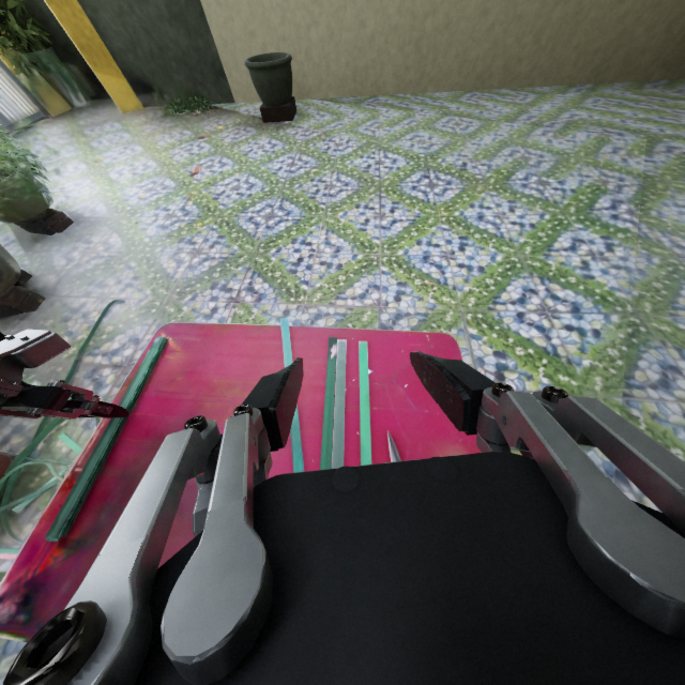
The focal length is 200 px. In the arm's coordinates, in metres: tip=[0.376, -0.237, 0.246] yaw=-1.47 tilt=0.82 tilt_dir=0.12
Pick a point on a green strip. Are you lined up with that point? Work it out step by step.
Green strip: pixel (326, 415)
Spot straight below the gripper: (355, 416)
Error right in the picture ≈ -0.046 m
Error up in the picture ≈ 0.004 m
Picture right, in the arm's axes = (cos(yaw), sin(yaw)) = (cos(-1.47), sin(-1.47)) = (0.101, -0.995)
Picture up, in the arm's axes = (-sin(yaw), cos(yaw)) = (0.995, 0.101)
Move = error right × picture right + error up × picture up = -0.046 × (0.101, -0.995) + 0.004 × (0.995, 0.101) = (-0.001, 0.046) m
Goal = tip + move = (0.376, -0.237) + (-0.001, 0.046) = (0.375, -0.191) m
Length of the move = √((-0.001)² + 0.046²) = 0.046 m
Lined up (within 0.02 m)? 0.046 ≥ 0.02, so no
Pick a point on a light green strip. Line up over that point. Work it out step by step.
Light green strip: pixel (366, 431)
Spot straight below the gripper: (355, 416)
Error right in the picture ≈ 0.015 m
Error up in the picture ≈ -0.025 m
Picture right, in the arm's axes = (cos(yaw), sin(yaw)) = (cos(-1.47), sin(-1.47)) = (0.101, -0.995)
Picture up, in the arm's axes = (-sin(yaw), cos(yaw)) = (0.995, 0.101)
Move = error right × picture right + error up × picture up = 0.015 × (0.101, -0.995) + (-0.025) × (0.995, 0.101) = (-0.023, -0.017) m
Goal = tip + move = (0.376, -0.237) + (-0.023, -0.017) = (0.353, -0.254) m
Length of the move = √((-0.023)² + (-0.017)²) = 0.029 m
Lined up already (within 0.02 m)? 0.029 ≥ 0.02, so no
